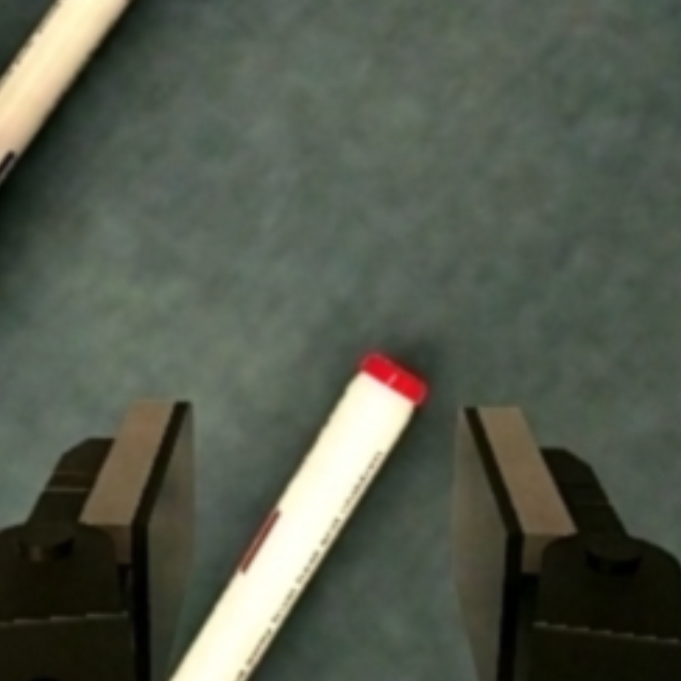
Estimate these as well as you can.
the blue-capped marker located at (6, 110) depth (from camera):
31.8 cm
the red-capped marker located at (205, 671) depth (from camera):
28.5 cm
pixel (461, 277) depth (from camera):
29.8 cm
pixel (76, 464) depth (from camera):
14.3 cm
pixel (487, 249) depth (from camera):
29.8 cm
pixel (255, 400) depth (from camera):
30.7 cm
